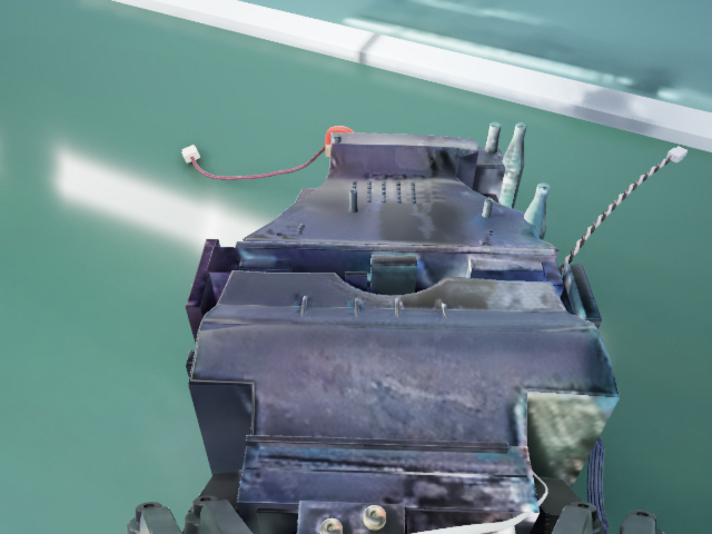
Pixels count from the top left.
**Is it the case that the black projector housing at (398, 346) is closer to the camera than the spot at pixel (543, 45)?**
yes

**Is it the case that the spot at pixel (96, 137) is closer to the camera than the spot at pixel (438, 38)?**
yes

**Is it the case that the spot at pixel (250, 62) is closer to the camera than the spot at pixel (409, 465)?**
no

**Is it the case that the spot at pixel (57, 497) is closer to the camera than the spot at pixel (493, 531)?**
no

